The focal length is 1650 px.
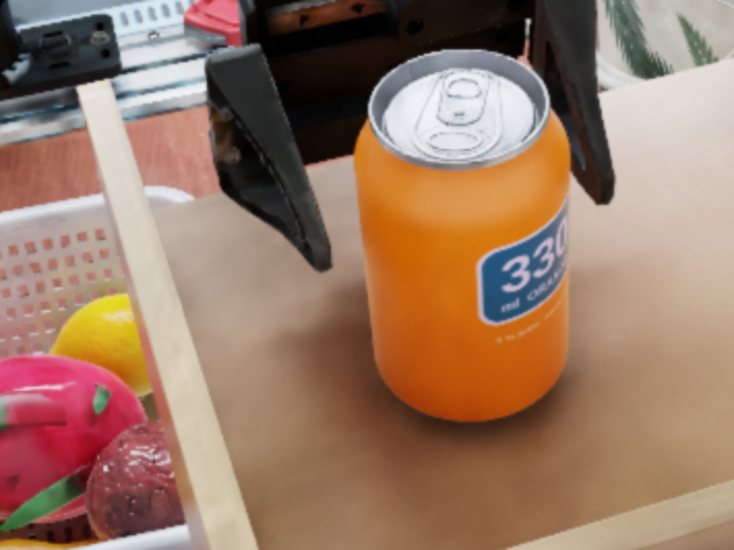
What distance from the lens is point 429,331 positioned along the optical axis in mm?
513

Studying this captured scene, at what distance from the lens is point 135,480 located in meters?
0.839

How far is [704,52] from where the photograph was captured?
2.908 ft

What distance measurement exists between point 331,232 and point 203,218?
51 millimetres

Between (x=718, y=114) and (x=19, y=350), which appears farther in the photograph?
(x=19, y=350)

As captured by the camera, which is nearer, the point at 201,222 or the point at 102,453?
the point at 201,222

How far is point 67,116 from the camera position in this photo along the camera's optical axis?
1206mm

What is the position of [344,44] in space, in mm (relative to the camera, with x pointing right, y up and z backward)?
(-8, 80, -571)

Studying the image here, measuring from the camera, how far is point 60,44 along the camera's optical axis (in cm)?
119.9

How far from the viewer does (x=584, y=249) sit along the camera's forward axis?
605 mm

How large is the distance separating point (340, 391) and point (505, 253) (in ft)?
0.336

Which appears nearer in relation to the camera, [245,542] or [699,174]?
[245,542]

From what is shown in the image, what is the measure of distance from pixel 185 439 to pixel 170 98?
0.788 meters

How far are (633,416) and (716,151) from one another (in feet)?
0.455

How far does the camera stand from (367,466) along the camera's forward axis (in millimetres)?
541

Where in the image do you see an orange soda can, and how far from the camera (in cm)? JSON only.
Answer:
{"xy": [503, 191], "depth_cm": 47.6}

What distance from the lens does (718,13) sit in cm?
84.7

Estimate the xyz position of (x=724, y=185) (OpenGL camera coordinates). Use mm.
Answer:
(136, 34, -623)
